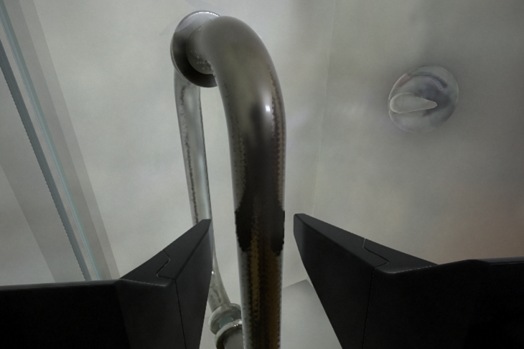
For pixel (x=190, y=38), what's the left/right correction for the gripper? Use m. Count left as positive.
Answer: 0.026
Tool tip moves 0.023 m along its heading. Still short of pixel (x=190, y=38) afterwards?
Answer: No.
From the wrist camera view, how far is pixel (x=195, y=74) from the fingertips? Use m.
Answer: 0.075
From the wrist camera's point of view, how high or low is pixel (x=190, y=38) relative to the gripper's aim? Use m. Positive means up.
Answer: 0.079
